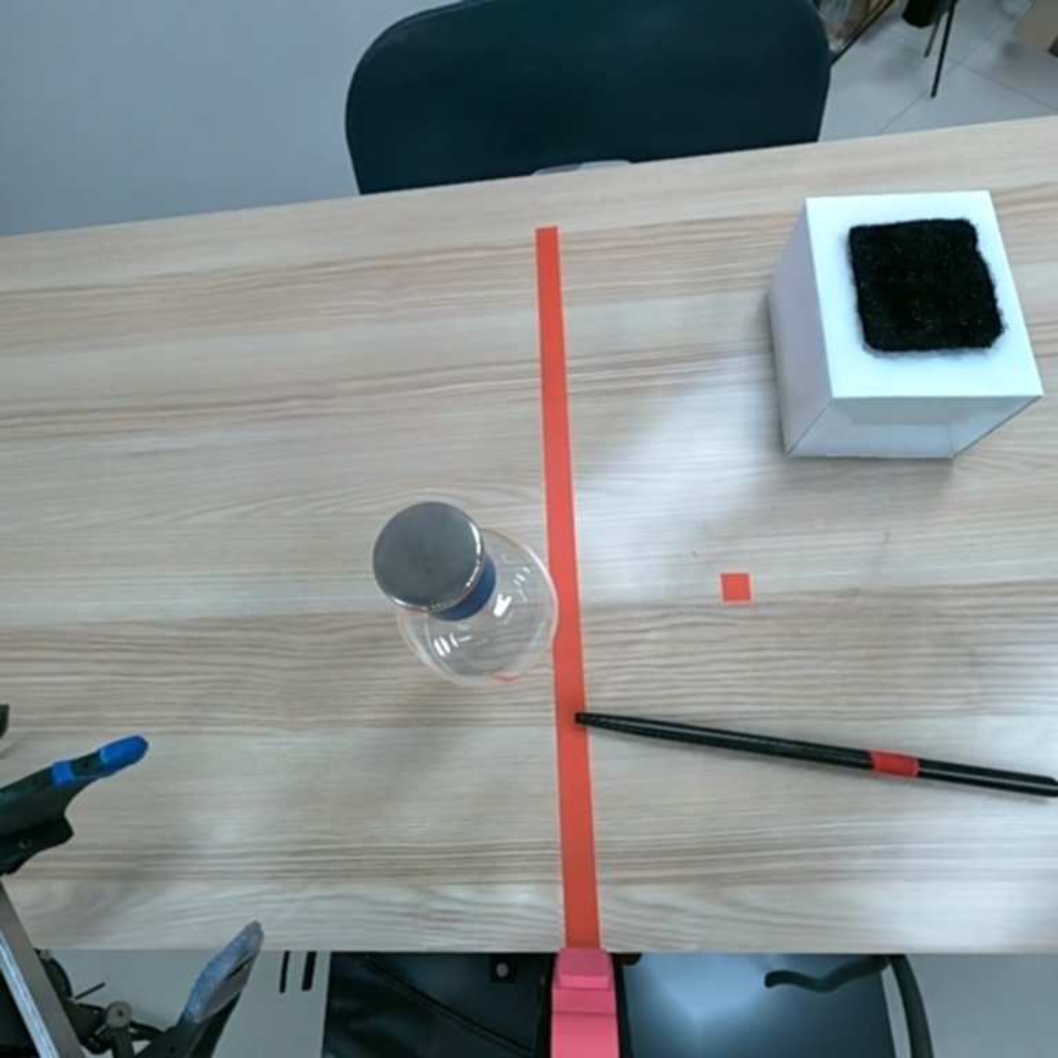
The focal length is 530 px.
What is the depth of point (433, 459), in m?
0.411
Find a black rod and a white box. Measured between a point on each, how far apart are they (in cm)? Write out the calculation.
Black rod: pixel (741, 744), depth ≈ 31.9 cm
White box: pixel (861, 401), depth ≈ 31.5 cm
Offset across the image ≈ 21.6 cm
Depth offset = 31.9 − 31.5 = 0.4 cm
Straight-line distance = √(offset across the image² + depth offset²) = √(21.6² + 0.4²) = 21.6 cm
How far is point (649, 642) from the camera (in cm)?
35.3
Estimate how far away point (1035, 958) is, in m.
0.844
